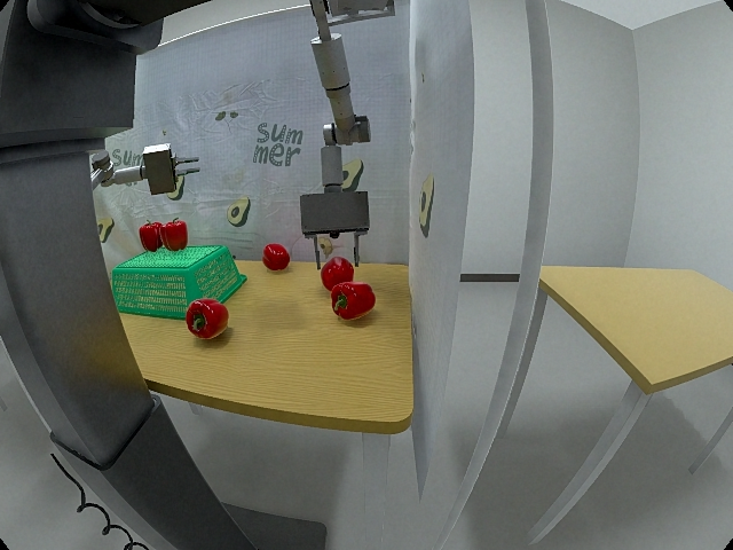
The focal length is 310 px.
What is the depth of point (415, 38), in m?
0.440
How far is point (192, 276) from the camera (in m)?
0.588
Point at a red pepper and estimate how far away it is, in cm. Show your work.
Pixel: (354, 296)
Edges: (332, 300), (375, 300)
Size in the image = 375 - 332 = 43 px
Actual size: about 8.3 cm
Distance = focal length * actual size / size in the image = 310 * 8.3 / 43 = 59.8 cm
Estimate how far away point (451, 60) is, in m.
0.258
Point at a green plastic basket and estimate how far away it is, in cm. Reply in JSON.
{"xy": [188, 268], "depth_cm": 58.6}
